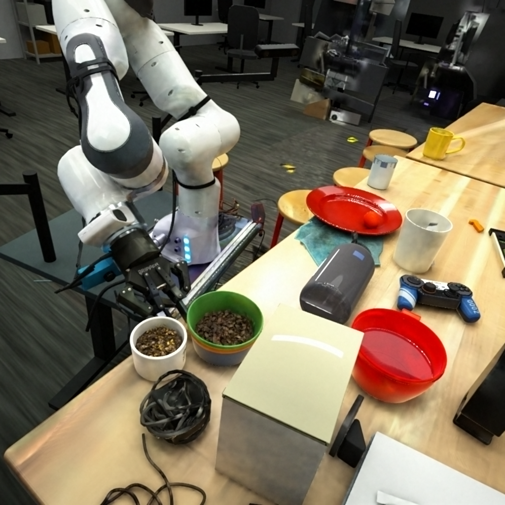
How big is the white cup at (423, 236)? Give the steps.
Real size: about 14.6 cm
Edges: (411, 272), (432, 211)
Apparent size = sqrt((432 - 411)^2 + (272 - 211)^2) = 65 px
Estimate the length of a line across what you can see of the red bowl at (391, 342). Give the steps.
Real size: about 14.1 cm
Edges: (398, 311), (399, 402)
Apparent size = sqrt((399 - 398)^2 + (402 - 311)^2) = 91 px
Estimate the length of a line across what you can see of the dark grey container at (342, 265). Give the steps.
Real size: about 9.1 cm
Edges: (317, 270), (362, 294)
Apparent size = sqrt((362 - 317)^2 + (294 - 270)^2) = 51 px
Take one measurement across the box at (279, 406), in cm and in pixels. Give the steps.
Real size: about 21.6 cm
Edges: (250, 489), (313, 314)
Apparent size = sqrt((313 - 250)^2 + (489 - 314)^2) = 186 px
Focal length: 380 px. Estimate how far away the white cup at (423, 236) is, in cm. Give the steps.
Depth = focal length * real size / apparent size = 380 * 14.6 / 65 = 85.4 cm
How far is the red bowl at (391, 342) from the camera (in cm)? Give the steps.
Depth = focal length * real size / apparent size = 380 * 14.1 / 91 = 58.9 cm
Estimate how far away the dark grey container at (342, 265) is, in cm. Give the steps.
Depth = focal length * real size / apparent size = 380 * 9.1 / 51 = 67.8 cm
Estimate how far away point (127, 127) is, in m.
0.540
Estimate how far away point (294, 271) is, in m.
0.802
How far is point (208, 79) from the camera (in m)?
1.430
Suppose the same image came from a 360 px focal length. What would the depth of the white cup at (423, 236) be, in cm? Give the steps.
Depth = focal length * real size / apparent size = 360 * 14.6 / 65 = 80.9 cm
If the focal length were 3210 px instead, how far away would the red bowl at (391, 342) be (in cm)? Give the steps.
Depth = focal length * real size / apparent size = 3210 * 14.1 / 91 = 497.4 cm
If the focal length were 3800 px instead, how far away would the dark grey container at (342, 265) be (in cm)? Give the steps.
Depth = focal length * real size / apparent size = 3800 * 9.1 / 51 = 678.0 cm
